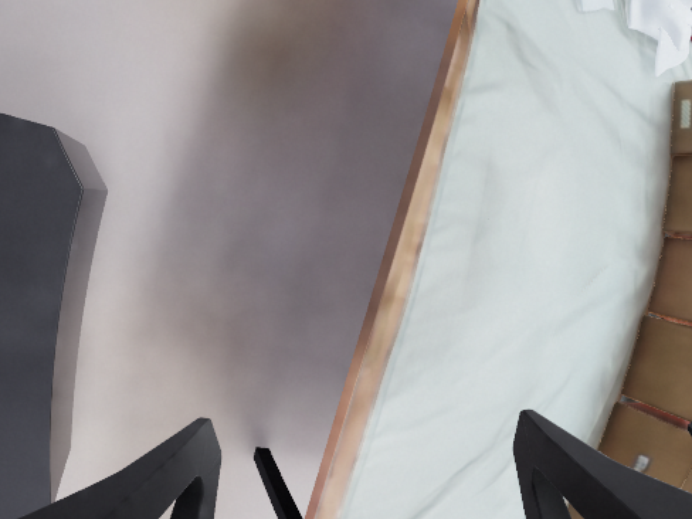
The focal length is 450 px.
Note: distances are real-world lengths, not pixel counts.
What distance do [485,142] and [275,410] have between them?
70.7 centimetres

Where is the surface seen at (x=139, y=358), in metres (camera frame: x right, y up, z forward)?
(-0.385, -0.185, 0.770)

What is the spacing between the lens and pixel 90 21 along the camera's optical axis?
2.127 feet

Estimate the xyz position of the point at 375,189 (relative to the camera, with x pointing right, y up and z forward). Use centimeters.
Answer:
(5.8, 14.1, 89.8)

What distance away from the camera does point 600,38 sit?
41.9 centimetres

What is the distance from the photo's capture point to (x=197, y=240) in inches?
30.90

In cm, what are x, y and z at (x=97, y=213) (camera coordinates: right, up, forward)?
(-38.5, 6.6, 62.2)

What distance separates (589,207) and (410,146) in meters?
0.53

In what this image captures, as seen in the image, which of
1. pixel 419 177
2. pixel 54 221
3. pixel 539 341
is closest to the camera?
pixel 419 177

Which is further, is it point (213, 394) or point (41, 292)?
point (213, 394)

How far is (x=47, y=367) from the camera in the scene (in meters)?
0.49

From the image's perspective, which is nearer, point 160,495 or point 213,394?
point 160,495

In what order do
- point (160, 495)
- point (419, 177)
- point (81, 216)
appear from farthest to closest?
point (81, 216) → point (419, 177) → point (160, 495)

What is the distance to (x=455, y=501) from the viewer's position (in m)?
0.42

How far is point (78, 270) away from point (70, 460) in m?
0.46

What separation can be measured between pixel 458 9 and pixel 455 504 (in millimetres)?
497

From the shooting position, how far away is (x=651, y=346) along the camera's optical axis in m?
0.48

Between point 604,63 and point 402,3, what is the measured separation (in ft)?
1.89

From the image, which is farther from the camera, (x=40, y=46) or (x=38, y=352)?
(x=40, y=46)

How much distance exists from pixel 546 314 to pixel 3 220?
0.64m

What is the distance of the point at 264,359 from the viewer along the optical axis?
2.822 feet

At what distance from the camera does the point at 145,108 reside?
71.6cm

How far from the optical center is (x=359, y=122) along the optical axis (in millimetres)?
867
